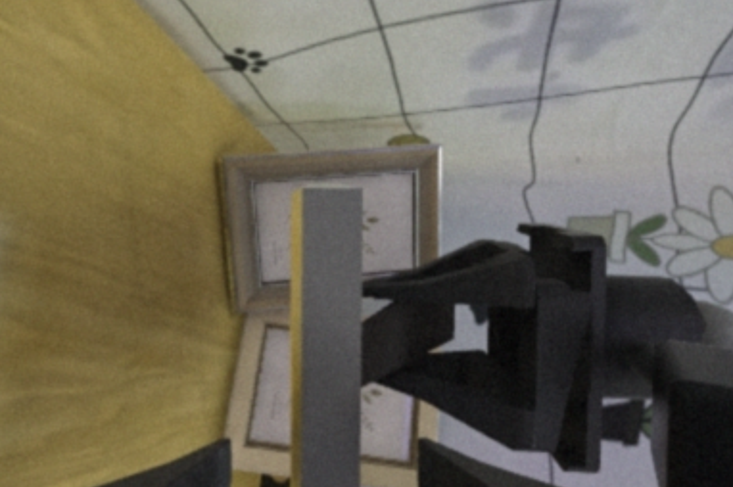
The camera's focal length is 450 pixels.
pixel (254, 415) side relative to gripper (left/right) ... left
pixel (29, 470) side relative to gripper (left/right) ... left
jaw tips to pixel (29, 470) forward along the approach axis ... 3.7 in
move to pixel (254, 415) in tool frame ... left by 2.4 in, down by 5.1 in and forward by 10.7 in
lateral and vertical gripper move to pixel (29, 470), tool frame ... left by 5.8 in and down by 2.6 in
